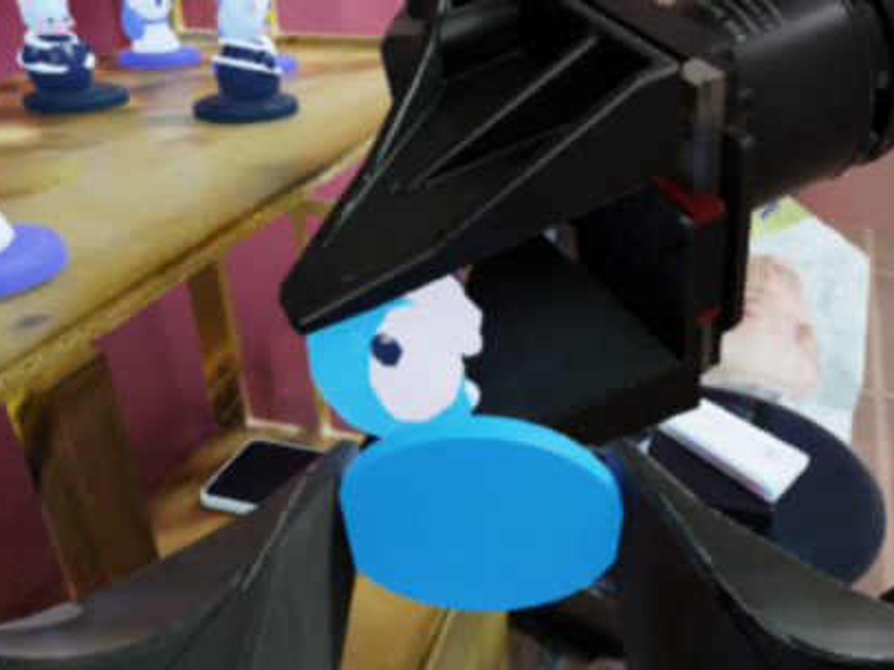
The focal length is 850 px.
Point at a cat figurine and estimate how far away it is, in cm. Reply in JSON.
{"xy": [254, 71], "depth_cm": 35.6}
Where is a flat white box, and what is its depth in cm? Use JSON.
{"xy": [718, 426], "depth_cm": 84.3}
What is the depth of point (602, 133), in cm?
14.8
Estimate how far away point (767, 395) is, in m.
1.027
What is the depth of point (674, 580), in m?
0.098
